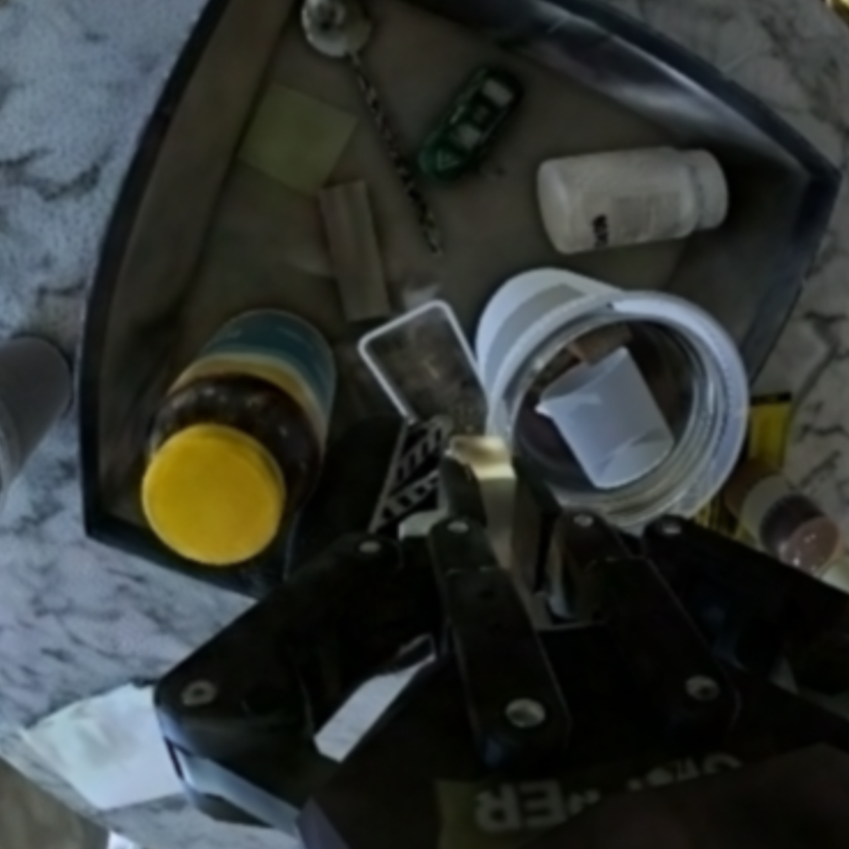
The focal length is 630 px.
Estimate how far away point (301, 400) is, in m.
0.263
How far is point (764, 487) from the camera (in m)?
0.373
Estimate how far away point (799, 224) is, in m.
0.234
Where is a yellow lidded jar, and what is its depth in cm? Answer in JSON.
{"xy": [264, 349], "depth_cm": 28.3}
